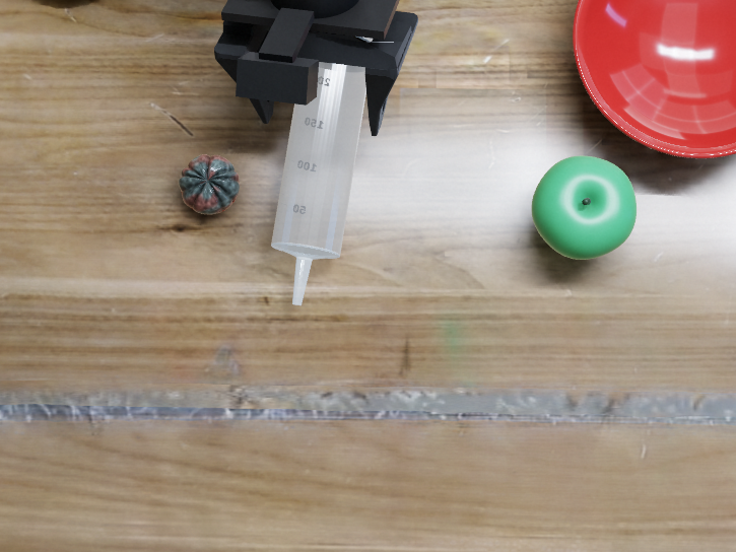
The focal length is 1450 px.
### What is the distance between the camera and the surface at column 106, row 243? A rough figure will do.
Somewhere near 1.00 metres.

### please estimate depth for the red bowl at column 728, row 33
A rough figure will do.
The red bowl at column 728, row 33 sits about 1.01 metres away.

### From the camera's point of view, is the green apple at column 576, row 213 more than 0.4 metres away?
Yes.

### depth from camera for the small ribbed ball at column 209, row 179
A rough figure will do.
The small ribbed ball at column 209, row 179 sits about 0.98 metres away.

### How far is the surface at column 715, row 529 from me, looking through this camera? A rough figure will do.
Roughly 0.96 metres.

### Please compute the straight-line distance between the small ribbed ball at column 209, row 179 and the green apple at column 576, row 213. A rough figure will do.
I'd say 0.25 metres.

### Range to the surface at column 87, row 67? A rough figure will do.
Roughly 1.02 metres.

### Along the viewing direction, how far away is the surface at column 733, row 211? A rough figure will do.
1.00 metres or so.

